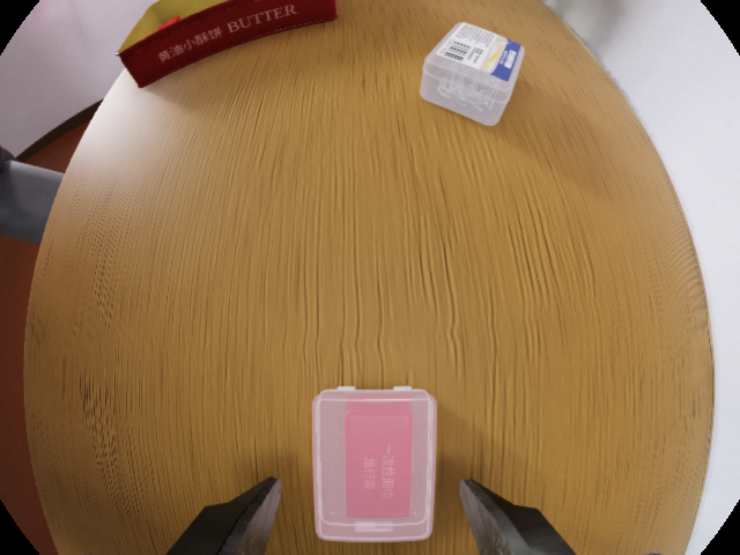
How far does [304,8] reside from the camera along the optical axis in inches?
7.99

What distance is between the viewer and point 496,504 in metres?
0.064

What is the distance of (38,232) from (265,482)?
0.751 meters

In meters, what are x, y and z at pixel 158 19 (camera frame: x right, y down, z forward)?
(-0.301, -0.369, 0.229)

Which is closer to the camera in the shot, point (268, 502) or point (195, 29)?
point (268, 502)

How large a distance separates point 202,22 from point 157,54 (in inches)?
2.30

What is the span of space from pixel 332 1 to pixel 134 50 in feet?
0.677

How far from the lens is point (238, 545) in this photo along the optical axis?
45 millimetres

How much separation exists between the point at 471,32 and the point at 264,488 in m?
0.298

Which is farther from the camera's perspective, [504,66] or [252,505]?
[504,66]

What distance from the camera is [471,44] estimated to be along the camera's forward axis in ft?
0.527

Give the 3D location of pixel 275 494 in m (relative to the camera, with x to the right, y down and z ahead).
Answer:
(-0.033, 0.076, 0.081)

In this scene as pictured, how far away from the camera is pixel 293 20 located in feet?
0.697

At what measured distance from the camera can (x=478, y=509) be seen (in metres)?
0.068

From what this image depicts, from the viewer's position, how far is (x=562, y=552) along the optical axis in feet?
0.119

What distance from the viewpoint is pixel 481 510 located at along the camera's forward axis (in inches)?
2.56
